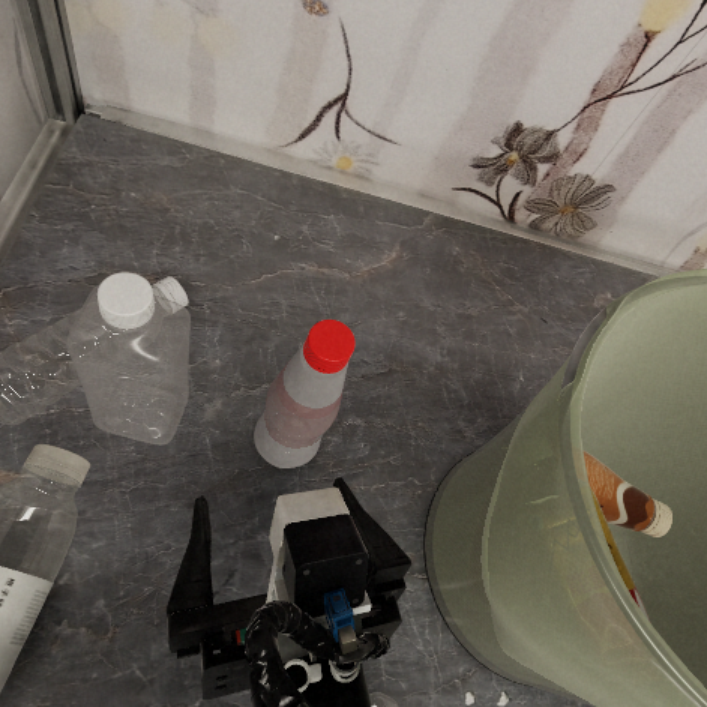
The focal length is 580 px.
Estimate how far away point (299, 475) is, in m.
0.511
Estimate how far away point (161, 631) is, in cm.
43.0
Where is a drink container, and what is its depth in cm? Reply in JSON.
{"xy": [5, 568], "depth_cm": 36.6}
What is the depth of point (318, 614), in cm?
24.3
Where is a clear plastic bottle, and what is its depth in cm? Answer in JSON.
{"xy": [5, 388], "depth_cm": 42.6}
